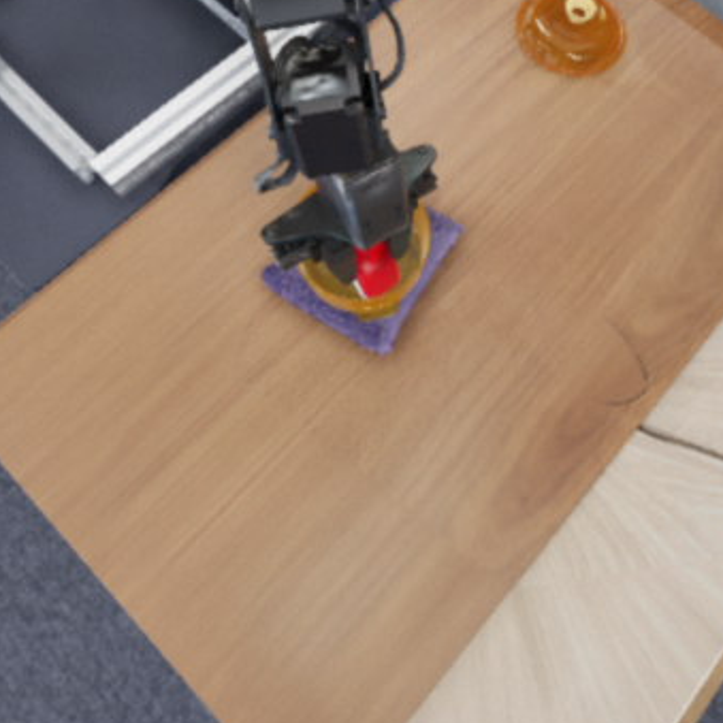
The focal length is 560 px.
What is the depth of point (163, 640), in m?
0.31
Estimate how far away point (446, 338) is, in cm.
37.2
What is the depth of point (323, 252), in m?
0.30
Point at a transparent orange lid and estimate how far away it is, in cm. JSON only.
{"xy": [576, 30], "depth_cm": 43.4}
